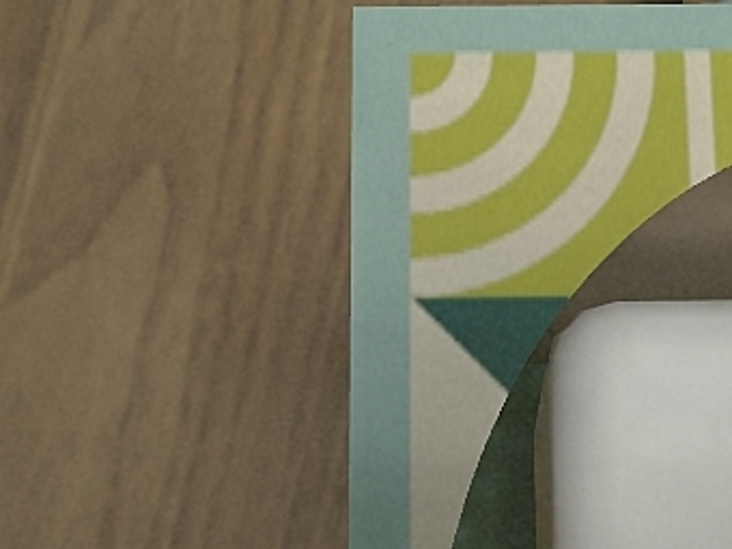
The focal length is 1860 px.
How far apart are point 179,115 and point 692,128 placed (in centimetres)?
24.2

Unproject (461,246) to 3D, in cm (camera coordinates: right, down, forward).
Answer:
(0.8, -0.2, 14.7)

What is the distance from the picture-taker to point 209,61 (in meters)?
0.38

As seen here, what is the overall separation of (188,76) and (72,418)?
0.241ft

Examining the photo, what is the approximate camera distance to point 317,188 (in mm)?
375

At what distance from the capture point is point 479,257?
14.7 cm

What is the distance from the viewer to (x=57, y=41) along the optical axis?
0.39 meters

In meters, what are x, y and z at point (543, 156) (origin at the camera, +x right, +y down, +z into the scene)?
(0.014, -0.010, 0.149)

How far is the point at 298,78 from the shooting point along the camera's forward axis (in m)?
0.38

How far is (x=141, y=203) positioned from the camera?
377 mm

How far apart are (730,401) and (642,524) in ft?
0.06

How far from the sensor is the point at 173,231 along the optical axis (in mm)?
375

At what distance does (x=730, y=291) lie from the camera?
236 mm

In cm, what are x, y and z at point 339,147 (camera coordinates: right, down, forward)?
(-0.5, -2.6, 37.7)

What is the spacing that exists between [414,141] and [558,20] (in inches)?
0.62

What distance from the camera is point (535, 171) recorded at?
148mm
